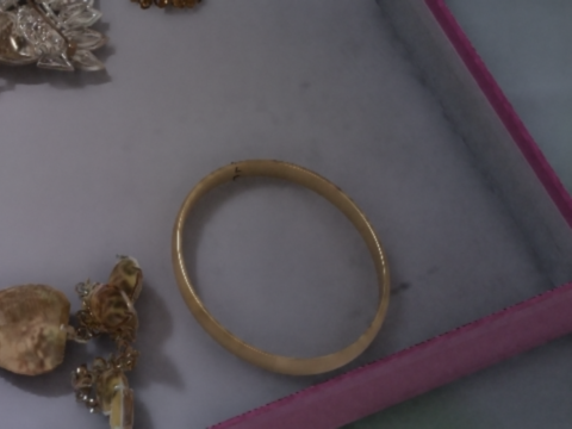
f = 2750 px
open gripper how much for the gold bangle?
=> The gold bangle: about 2.6 inches.
